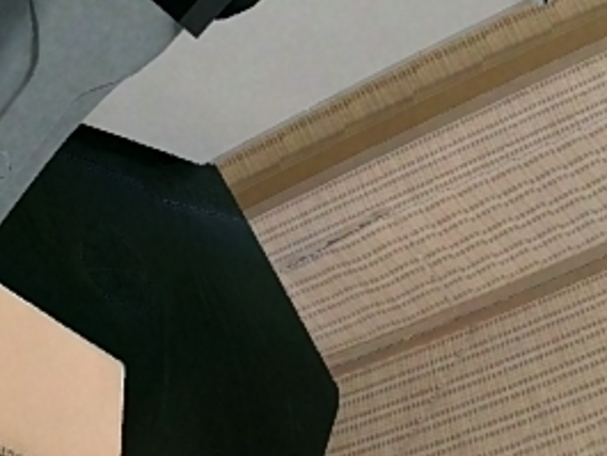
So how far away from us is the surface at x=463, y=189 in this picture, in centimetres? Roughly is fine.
About 143 centimeters from the camera.
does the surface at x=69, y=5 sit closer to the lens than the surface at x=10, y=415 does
Yes
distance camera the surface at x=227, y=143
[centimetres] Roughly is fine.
Roughly 92 centimeters.
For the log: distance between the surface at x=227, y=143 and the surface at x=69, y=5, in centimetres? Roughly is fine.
My estimate is 71 centimeters.
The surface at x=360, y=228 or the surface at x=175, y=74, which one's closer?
The surface at x=175, y=74 sits closer.
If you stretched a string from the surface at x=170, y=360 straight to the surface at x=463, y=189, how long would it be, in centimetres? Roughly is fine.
About 87 centimeters apart.
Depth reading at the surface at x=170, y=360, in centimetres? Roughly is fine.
About 74 centimeters.
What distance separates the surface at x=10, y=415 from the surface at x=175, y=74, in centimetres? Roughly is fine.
It comes to 38 centimeters.
